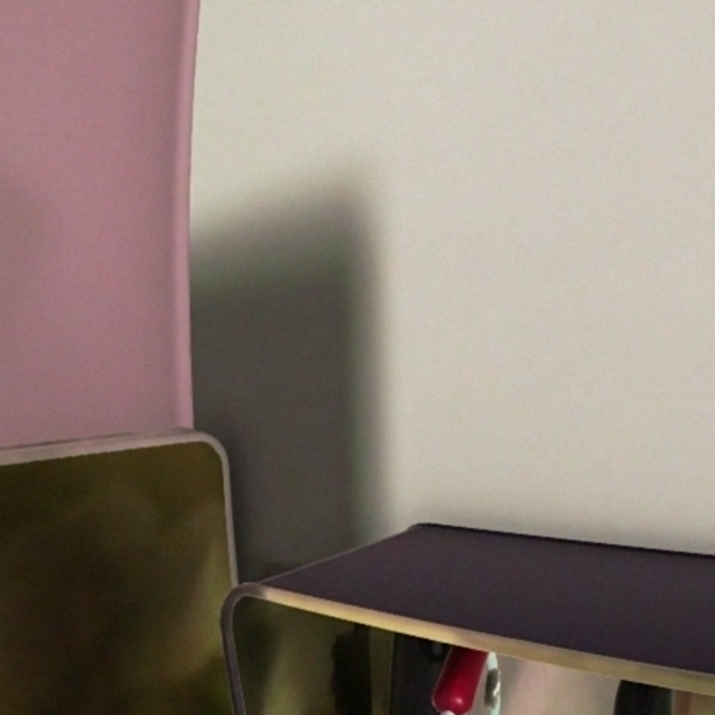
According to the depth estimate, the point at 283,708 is 4.4 inches from the camera.
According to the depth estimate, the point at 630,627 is 2.7 inches from the camera.
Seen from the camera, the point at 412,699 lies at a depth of 4.7 inches.
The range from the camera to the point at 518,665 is 4.6 inches.
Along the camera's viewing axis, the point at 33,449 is 5.7 inches out.
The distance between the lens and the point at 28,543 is 5.5 inches.
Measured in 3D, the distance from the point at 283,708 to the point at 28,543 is 2.8 inches.
